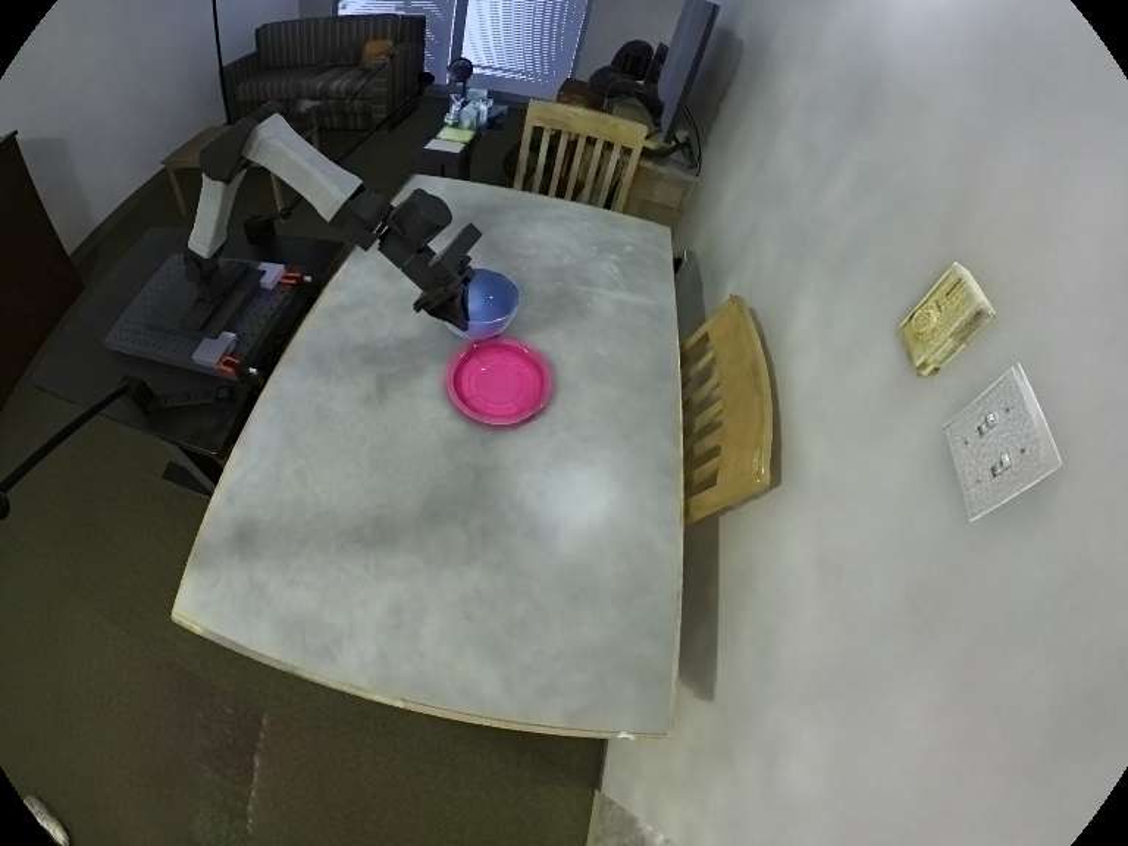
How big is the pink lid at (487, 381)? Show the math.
True size ≈ 17.7 cm
Opposite edges: (446, 381), (550, 381)
Size in the image = 550 − 446 = 104 px
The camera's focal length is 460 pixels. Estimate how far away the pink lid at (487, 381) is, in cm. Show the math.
Depth = focal length × true size / size in the image = 460 × 17.7 / 104 = 78.3 cm
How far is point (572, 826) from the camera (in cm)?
94.4
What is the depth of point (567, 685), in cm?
54.0
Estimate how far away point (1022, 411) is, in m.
0.258
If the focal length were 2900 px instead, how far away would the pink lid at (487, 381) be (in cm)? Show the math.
Depth = focal length × true size / size in the image = 2900 × 17.7 / 104 = 493.6 cm
